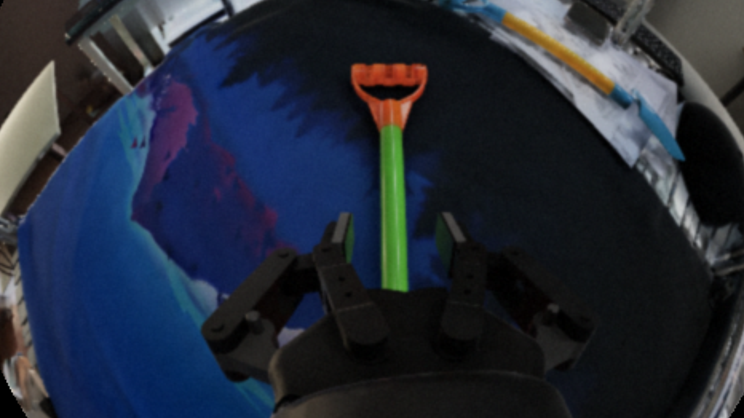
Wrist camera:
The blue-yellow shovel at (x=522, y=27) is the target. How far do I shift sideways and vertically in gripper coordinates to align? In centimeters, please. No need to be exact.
Right: 18 centimeters / up: 17 centimeters.
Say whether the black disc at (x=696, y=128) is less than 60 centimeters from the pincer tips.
Yes.
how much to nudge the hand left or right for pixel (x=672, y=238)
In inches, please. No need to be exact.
Right: 14 inches.
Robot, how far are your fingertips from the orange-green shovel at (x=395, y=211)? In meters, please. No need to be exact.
0.05 meters.
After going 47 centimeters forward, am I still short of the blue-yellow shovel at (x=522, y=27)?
No.
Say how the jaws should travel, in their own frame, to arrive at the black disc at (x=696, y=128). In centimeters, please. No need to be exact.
Right: 43 centimeters / up: 8 centimeters / forward: 8 centimeters.
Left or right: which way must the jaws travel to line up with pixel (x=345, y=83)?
Left.
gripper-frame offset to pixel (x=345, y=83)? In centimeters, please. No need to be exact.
Left: 5 centimeters / up: 9 centimeters / forward: 17 centimeters.
